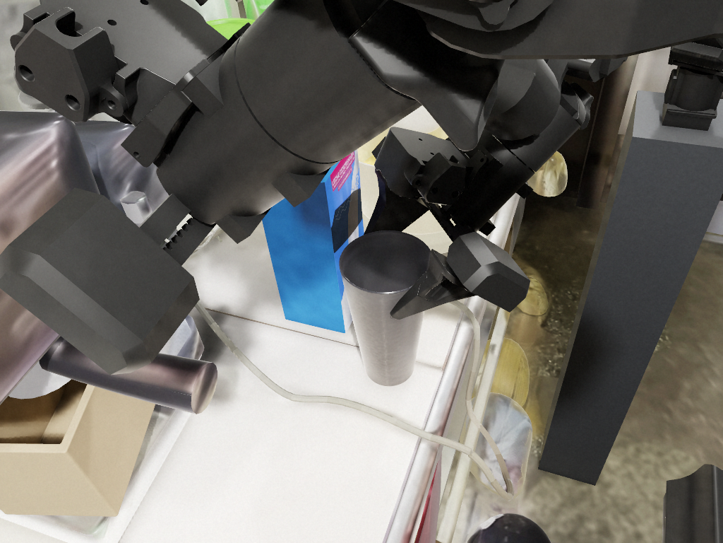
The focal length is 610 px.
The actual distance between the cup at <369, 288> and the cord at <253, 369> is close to 0.137 m.
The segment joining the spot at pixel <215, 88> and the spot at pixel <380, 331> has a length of 0.333 m.
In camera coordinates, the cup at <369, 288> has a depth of 0.566 m.
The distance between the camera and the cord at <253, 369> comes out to 0.584 m.
